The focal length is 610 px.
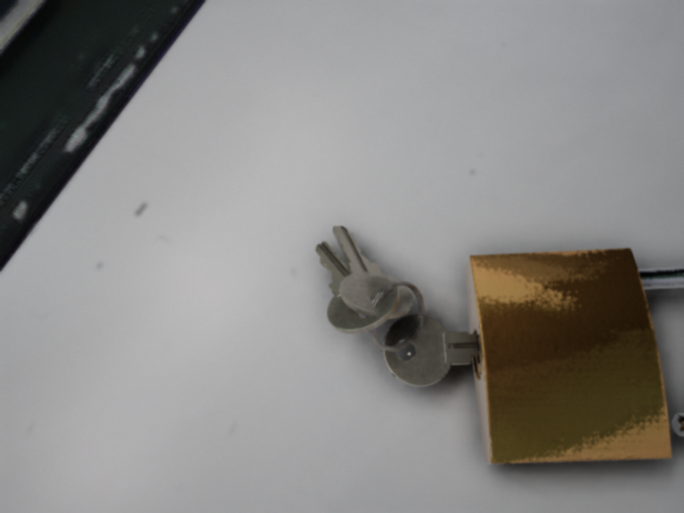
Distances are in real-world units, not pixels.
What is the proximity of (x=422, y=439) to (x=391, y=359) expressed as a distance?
0.02 metres

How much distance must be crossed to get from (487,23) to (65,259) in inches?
6.43

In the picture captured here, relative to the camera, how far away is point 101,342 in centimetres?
18.1

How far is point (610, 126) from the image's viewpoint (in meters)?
0.20

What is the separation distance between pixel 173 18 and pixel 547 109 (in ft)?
0.45

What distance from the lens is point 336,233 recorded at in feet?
0.60

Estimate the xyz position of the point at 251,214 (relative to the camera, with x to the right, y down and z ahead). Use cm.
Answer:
(-2.9, -1.3, 19.3)

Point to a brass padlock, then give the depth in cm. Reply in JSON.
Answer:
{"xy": [549, 386], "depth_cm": 15.2}

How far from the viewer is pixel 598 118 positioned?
19.8 centimetres

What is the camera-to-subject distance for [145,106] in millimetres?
210

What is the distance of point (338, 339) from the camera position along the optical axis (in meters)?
0.18

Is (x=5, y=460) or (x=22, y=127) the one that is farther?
(x=22, y=127)

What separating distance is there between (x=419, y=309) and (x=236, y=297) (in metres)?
0.06

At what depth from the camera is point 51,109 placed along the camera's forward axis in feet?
0.69

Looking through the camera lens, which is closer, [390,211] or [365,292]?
[365,292]

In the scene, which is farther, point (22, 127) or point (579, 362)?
point (22, 127)

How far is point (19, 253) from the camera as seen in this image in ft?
0.63

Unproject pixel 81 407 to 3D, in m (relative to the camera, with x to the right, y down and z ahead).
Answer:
(-0.075, 0.043, 0.174)
